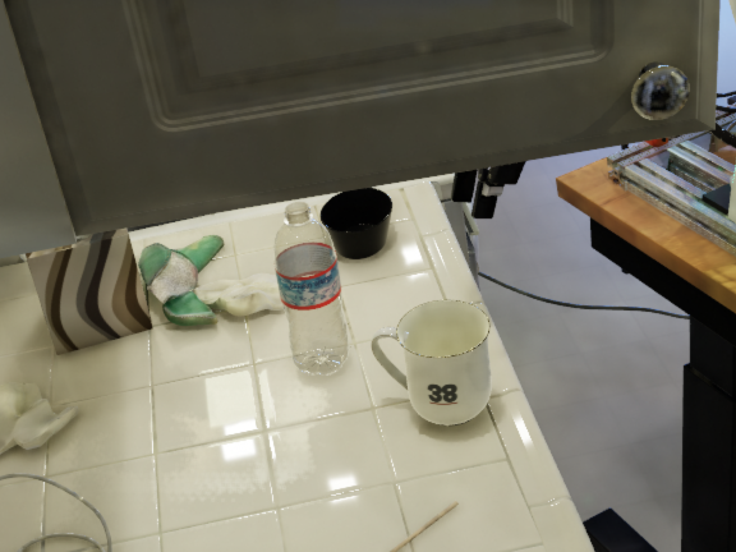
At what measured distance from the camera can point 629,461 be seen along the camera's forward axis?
244.7cm

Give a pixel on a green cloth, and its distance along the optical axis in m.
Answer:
(161, 261), 1.480 m

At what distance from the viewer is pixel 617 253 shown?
173.6cm

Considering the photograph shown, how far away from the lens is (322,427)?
1.25 m

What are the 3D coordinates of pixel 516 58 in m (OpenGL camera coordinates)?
(0.082, 0.120, -0.690)

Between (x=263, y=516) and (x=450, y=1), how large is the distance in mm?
635

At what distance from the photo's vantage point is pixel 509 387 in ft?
4.15

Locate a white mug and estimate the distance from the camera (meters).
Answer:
[459, 332], 1.246 meters

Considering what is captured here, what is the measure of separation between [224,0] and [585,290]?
2352mm

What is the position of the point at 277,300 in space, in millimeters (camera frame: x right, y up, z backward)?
(-103, -28, -1424)

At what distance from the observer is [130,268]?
1.38 metres

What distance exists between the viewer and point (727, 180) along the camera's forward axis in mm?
1657

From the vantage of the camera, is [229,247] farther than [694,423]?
No

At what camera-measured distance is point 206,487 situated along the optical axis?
3.941 feet

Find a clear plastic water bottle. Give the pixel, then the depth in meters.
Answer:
[312, 247], 1.225 meters

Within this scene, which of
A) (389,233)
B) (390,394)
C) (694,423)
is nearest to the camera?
(390,394)

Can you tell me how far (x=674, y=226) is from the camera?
5.423 ft

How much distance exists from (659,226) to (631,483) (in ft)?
2.89

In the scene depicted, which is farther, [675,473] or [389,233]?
[675,473]

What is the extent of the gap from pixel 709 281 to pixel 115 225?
1010 millimetres
